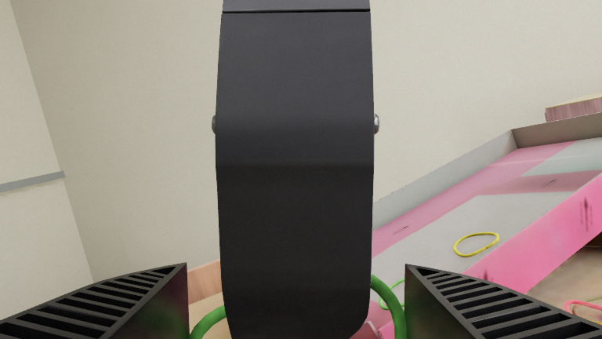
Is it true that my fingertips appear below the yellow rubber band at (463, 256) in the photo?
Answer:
yes
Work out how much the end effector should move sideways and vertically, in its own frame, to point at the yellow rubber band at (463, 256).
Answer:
5.2 inches to the right, 2.3 inches down
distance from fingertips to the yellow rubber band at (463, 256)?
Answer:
~11.3 inches
